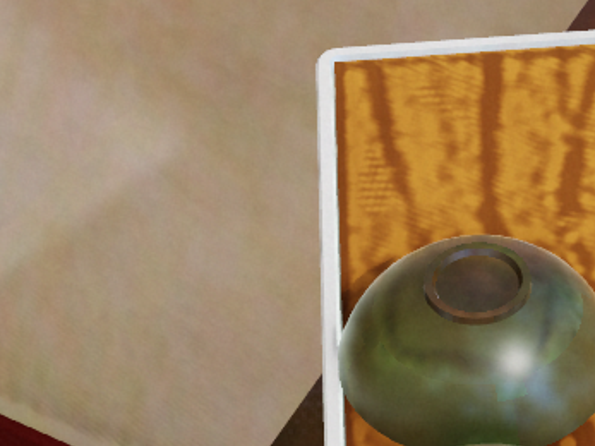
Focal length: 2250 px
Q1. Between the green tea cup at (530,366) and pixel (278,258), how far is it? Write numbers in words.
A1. Seventy-eight centimetres

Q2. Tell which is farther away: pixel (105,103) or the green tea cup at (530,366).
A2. Pixel (105,103)

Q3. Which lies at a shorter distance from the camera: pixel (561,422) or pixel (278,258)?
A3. Pixel (561,422)

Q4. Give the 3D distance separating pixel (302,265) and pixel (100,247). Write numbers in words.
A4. Seventeen centimetres

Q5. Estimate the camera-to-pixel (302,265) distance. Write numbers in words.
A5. One hundred forty centimetres

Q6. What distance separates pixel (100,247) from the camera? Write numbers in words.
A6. One hundred fifty-one centimetres

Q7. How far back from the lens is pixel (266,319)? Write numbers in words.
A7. One hundred forty-six centimetres

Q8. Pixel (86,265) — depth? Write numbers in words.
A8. One hundred fifty-three centimetres

